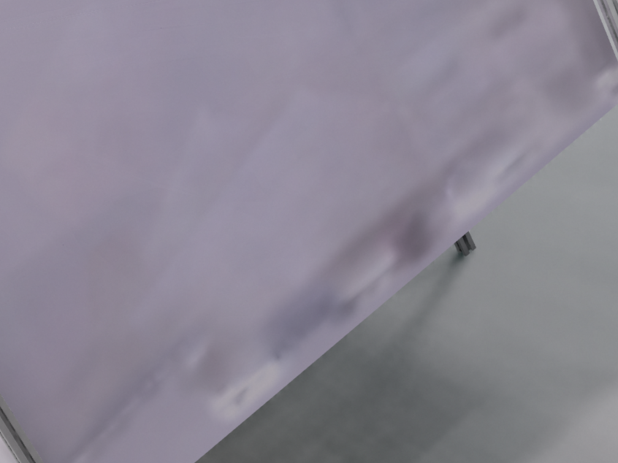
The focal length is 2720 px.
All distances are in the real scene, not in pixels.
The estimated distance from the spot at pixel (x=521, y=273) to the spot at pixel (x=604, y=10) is 1.1 m.
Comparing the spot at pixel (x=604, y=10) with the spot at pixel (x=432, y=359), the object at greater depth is the spot at pixel (x=432, y=359).
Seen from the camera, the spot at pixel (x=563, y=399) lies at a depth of 5.2 m.
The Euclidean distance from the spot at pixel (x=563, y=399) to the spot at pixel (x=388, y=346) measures 0.5 m.
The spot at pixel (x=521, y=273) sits 5.6 m from the camera.
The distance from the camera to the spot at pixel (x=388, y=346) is 5.5 m.
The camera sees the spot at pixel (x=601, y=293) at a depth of 5.4 m.
